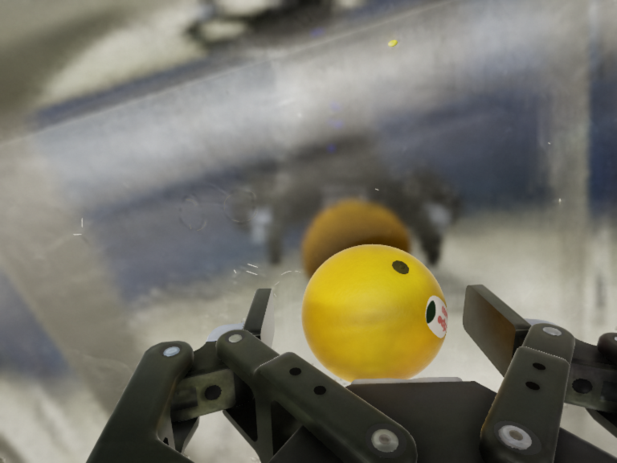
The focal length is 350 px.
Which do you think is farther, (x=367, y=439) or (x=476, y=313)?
(x=476, y=313)

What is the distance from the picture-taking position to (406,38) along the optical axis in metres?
0.139

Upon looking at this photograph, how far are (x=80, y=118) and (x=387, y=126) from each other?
12.9 centimetres

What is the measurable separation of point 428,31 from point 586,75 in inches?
2.67

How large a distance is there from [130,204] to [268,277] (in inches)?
2.92

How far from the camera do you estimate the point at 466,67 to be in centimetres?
14.4

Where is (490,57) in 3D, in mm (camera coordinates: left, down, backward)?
(-73, -70, -142)

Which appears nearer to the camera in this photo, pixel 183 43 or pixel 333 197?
pixel 183 43

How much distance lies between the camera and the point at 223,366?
0.350 ft

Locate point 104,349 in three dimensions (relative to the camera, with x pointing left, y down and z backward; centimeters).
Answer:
(11.2, 6.5, -19.5)

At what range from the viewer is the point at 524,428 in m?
0.071

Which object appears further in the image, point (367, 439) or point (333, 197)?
point (333, 197)

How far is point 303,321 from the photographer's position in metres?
0.150

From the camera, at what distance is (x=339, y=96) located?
148 millimetres

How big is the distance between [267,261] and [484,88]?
0.124 metres

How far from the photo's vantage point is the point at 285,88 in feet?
0.478

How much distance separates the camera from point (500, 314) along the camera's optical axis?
12.9cm
